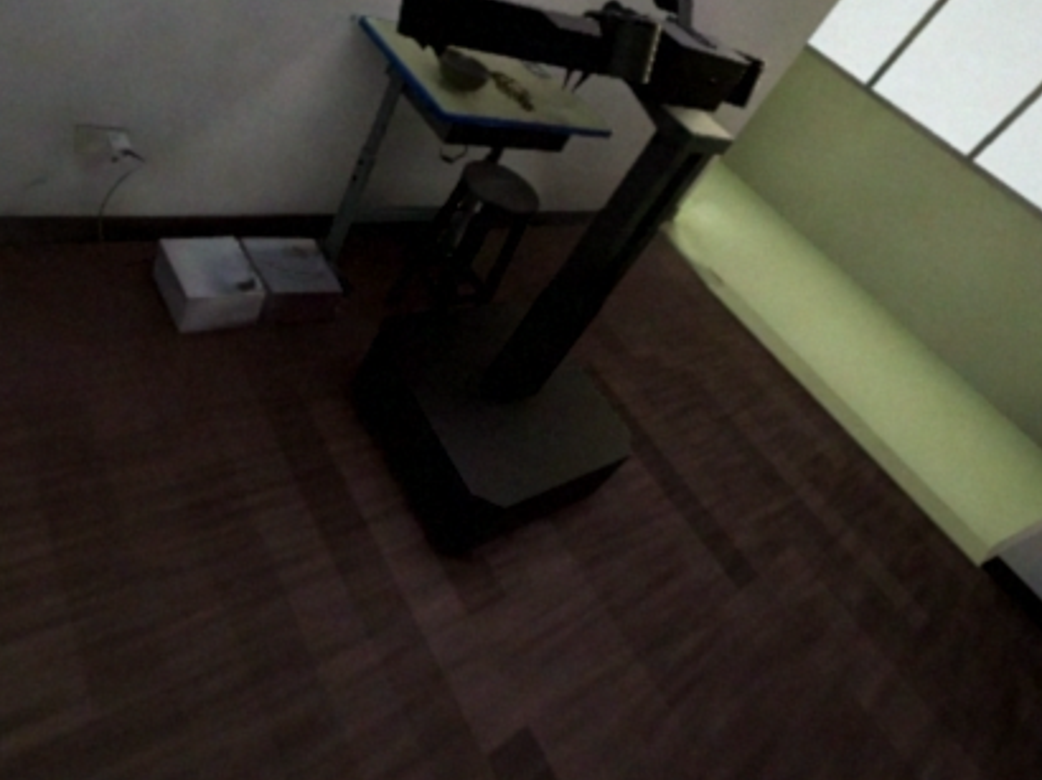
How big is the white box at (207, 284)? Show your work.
True span: about 27.2 cm
Opposite edges: (158, 286), (258, 282)
Apparent span = sqrt((258 - 158)^2 + (286 - 282)^2) = 100 px
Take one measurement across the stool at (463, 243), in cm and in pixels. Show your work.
True span: about 26.2 cm
Opposite edges: (432, 225), (505, 269)
Apparent span = sqrt((505 - 432)^2 + (269 - 225)^2) = 85 px
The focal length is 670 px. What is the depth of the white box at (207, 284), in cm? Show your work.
Depth = focal length * true span / apparent span = 670 * 27.2 / 100 = 182.2 cm
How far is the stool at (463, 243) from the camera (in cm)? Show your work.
Depth = focal length * true span / apparent span = 670 * 26.2 / 85 = 206.5 cm
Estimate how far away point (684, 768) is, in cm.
153.5
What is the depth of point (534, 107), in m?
1.852
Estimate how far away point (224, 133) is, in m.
1.845
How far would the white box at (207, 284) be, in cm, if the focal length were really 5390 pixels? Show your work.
Depth = focal length * true span / apparent span = 5390 * 27.2 / 100 = 1466.1 cm
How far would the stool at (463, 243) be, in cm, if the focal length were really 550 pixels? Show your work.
Depth = focal length * true span / apparent span = 550 * 26.2 / 85 = 169.5 cm
